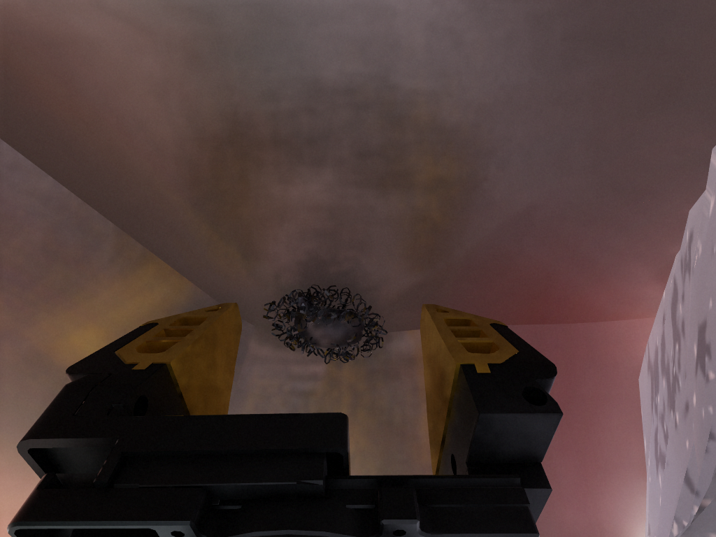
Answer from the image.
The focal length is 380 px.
Question: does the spot at pixel column 229, row 358 exceed 30 centimetres in distance from the camera
Reply YES or NO.
Answer: NO.

Question: Please report the distance between the lens and the wire wool ring @ column 321, row 320. Tell me briefly.
Answer: It's 17.0 centimetres away.

Question: For the spot at pixel column 537, row 507 and the spot at pixel column 365, row 487, which is farther from the camera? Tell me briefly.
Answer: The spot at pixel column 537, row 507, by depth.

Question: What's the camera's distance to the spot at pixel column 419, row 475? Tell me briefly.
Answer: I'd say 7.8 centimetres.

Question: Please report the distance between the lens and the spot at pixel column 147, row 356. Tell me briefly.
Answer: 10.7 centimetres from the camera.

Question: How far away does the spot at pixel column 314, row 531 sit from the point where this was shot? Tell me briefly.
Answer: 6.9 centimetres.

Question: Guess how far the spot at pixel column 428, row 323 is from the lens. Tell me briefly.
Answer: It's 14.8 centimetres away.

